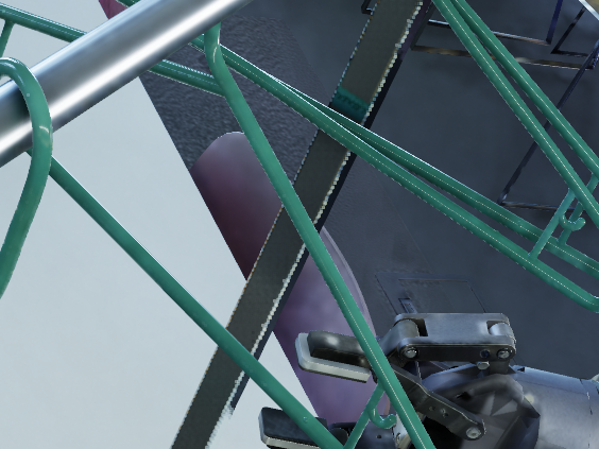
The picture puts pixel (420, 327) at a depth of 107 centimetres.
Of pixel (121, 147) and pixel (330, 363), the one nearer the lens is pixel (330, 363).
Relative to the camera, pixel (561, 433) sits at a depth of 108 centimetres.
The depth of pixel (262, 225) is 238 centimetres.
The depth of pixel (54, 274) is 212 centimetres.
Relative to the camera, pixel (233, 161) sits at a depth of 241 centimetres.
